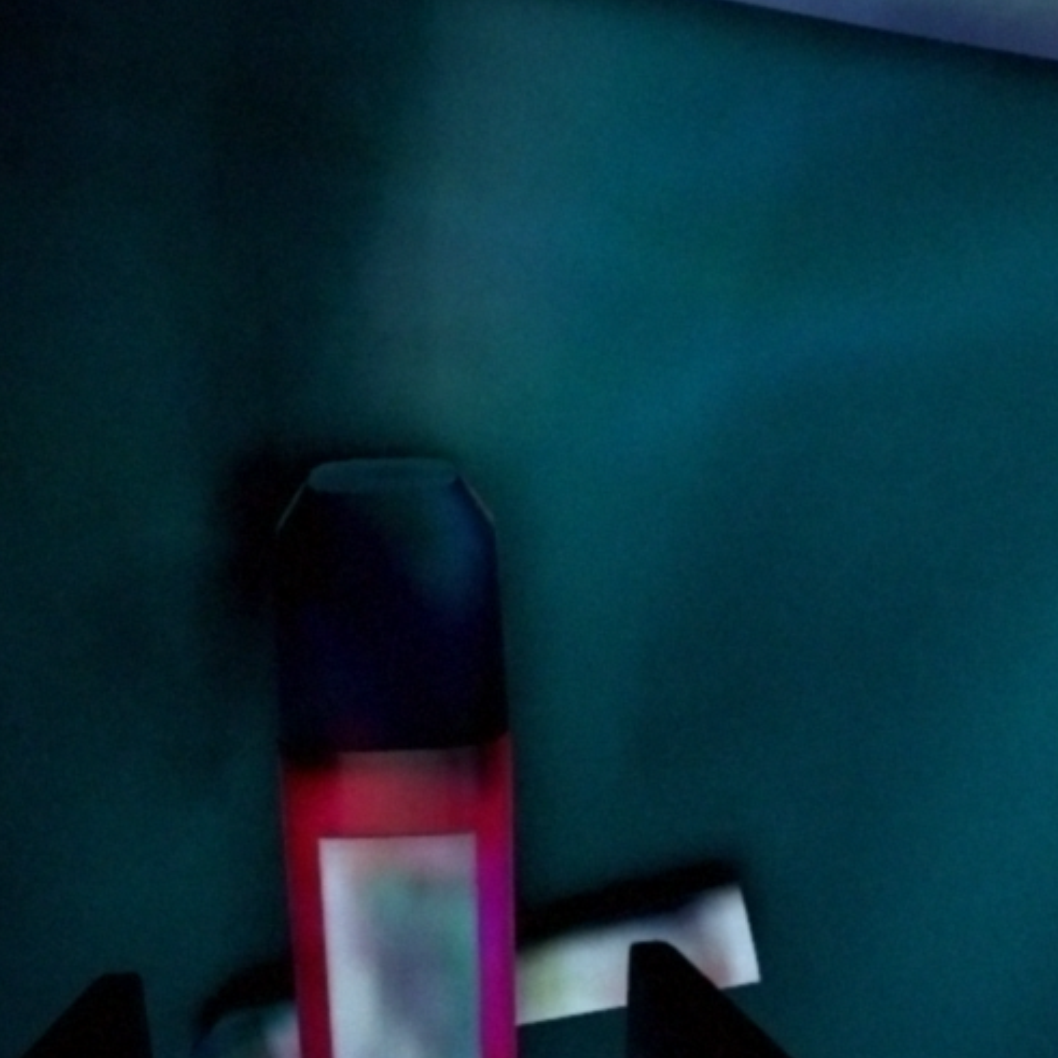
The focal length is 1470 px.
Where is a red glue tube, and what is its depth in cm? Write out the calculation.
Pixel: (419, 923)
Endpoints: (291, 923), (514, 916)
Size in the image = sqrt((514 - 291)^2 + (923 - 916)^2) = 223 px
True size ≈ 1.9 cm
Depth = focal length * true size / size in the image = 1470 * 1.9 / 223 = 12.5 cm
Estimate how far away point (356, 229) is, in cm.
11.1
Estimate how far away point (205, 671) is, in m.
0.13
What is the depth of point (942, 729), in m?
0.13
